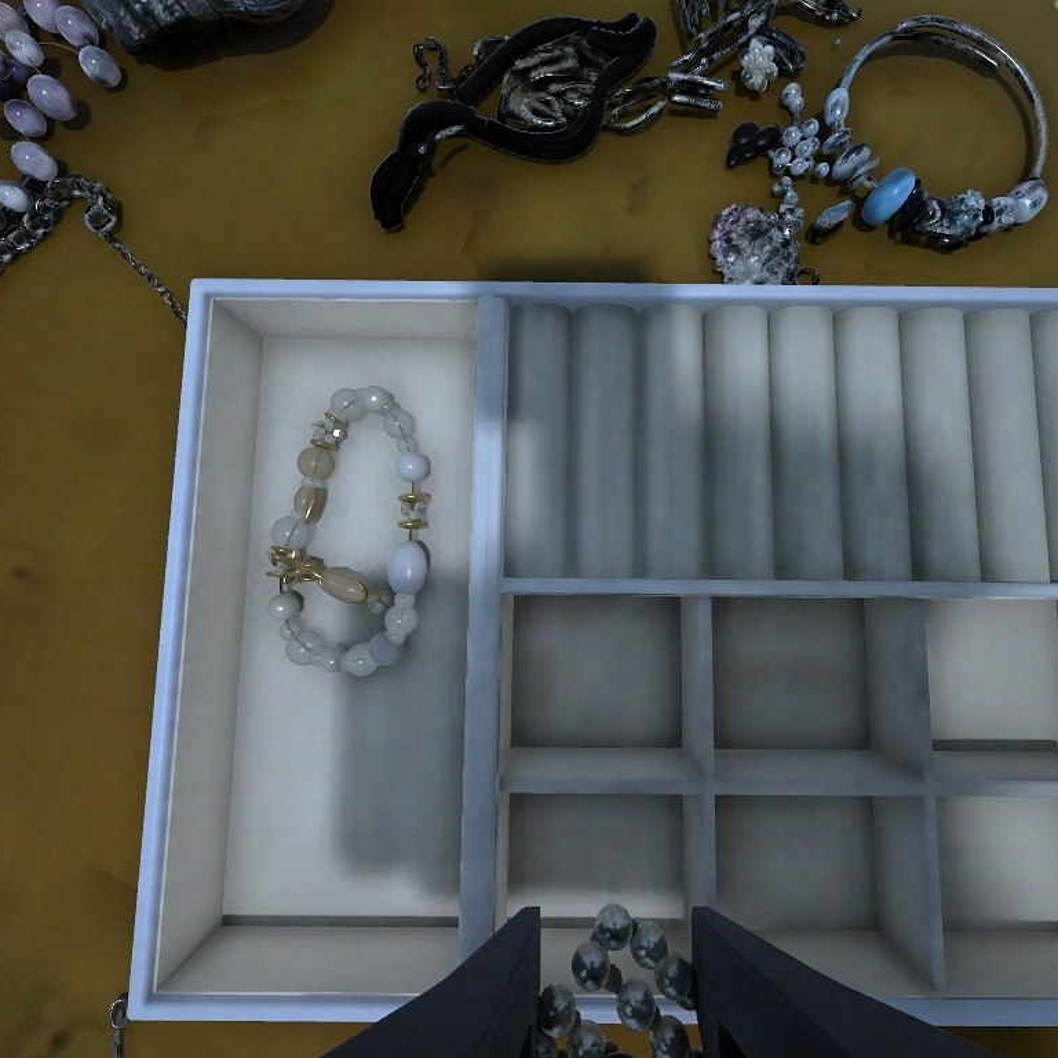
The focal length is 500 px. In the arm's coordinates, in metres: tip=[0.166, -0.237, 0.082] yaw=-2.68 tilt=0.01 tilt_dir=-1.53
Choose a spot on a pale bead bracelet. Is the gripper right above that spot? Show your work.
Pale bead bracelet: pixel (312, 650)
Going straight down, the gripper lands at: (602, 822)
Error right in the image: about -0.069 m
Error up in the image: about 0.042 m
Image right, in the arm's axes = (cos(yaw), sin(yaw)) = (cos(-2.68), sin(-2.68)) = (-0.895, -0.445)
Image up, in the arm's axes = (-sin(yaw), cos(yaw)) = (0.445, -0.895)
Move = error right * image right + error up * image up = -0.069 * (-0.895, -0.445) + 0.042 * (0.445, -0.895) = (0.080, -0.007) m
Target = tip + move = (0.166, -0.237) + (0.080, -0.007) = (0.246, -0.244) m
Length of the move = sqrt(0.080^2 + (-0.007)^2) = 0.080 m
Lined up (within 0.02 m)? 0.080 >= 0.02, so no
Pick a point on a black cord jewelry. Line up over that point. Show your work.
Black cord jewelry: pixel (550, 123)
Going straight down, the gripper lands at: (602, 822)
Error right in the image: about -0.013 m
Error up in the image: about 0.184 m
Image right, in the arm's axes = (cos(yaw), sin(yaw)) = (cos(-2.68), sin(-2.68)) = (-0.895, -0.445)
Image up, in the arm's axes = (-sin(yaw), cos(yaw)) = (0.445, -0.895)
Move = error right * image right + error up * image up = -0.013 * (-0.895, -0.445) + 0.184 * (0.445, -0.895) = (0.094, -0.159) m
Target = tip + move = (0.166, -0.237) + (0.094, -0.159) = (0.260, -0.396) m
Length of the move = sqrt(0.094^2 + (-0.159)^2) = 0.185 m
Already lined up (within 0.02 m)? 0.185 >= 0.02, so no
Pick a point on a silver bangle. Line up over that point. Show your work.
Silver bangle: pixel (940, 216)
Going straight down, the gripper lands at: (602, 822)
Error right in the image: about 0.087 m
Error up in the image: about 0.152 m
Image right, in the arm's axes = (cos(yaw), sin(yaw)) = (cos(-2.68), sin(-2.68)) = (-0.895, -0.445)
Image up, in the arm's axes = (-sin(yaw), cos(yaw)) = (0.445, -0.895)
Move = error right * image right + error up * image up = 0.087 * (-0.895, -0.445) + 0.152 * (0.445, -0.895) = (-0.010, -0.175) m
Target = tip + move = (0.166, -0.237) + (-0.010, -0.175) = (0.156, -0.412) m
Length of the move = sqrt((-0.010)^2 + (-0.175)^2) = 0.175 m
Already lined up (within 0.02 m)? 0.175 >= 0.02, so no
